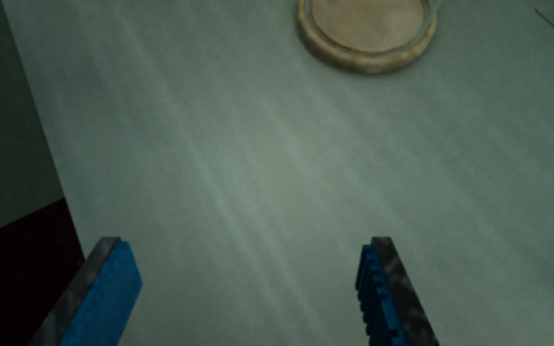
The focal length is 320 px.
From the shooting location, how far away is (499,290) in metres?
0.28

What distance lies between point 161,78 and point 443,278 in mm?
352

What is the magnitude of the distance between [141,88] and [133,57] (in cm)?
4.7

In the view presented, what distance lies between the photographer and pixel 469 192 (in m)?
0.31

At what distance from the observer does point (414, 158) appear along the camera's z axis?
0.33m

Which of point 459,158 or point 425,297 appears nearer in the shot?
point 425,297

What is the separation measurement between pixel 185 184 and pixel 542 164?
1.181 feet

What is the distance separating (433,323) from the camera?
0.891 ft

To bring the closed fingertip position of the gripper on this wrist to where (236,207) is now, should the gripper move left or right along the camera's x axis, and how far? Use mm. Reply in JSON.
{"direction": "left", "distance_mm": 29}

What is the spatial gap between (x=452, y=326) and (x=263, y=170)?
215mm

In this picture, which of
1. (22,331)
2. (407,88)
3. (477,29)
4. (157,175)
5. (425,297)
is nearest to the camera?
(425,297)

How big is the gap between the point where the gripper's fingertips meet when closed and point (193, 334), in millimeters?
201

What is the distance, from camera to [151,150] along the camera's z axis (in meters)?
0.33

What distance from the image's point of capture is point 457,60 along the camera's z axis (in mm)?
374

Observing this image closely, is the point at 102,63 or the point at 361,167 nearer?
the point at 361,167

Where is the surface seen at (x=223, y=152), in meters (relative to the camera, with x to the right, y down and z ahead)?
(-0.055, -0.021, 0.331)

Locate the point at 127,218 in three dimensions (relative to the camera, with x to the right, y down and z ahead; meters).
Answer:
(-0.142, 0.043, 0.306)

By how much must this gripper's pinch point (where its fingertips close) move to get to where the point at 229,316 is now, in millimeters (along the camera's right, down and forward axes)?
(-31, 92, 166)

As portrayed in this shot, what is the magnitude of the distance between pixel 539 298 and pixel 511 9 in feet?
1.13

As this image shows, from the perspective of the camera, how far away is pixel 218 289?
0.28 m

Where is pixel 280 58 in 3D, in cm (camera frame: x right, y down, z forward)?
(0.5, -13.4, 37.6)

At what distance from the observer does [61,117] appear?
1.139 ft

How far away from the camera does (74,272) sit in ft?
2.31

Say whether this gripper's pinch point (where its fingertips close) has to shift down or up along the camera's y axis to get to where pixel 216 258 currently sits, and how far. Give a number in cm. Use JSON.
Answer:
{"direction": "down", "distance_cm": 4.7}

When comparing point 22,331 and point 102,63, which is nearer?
point 102,63

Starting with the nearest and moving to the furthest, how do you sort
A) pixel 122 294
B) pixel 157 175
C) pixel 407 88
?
pixel 122 294
pixel 157 175
pixel 407 88

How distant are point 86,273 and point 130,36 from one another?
1.236 ft
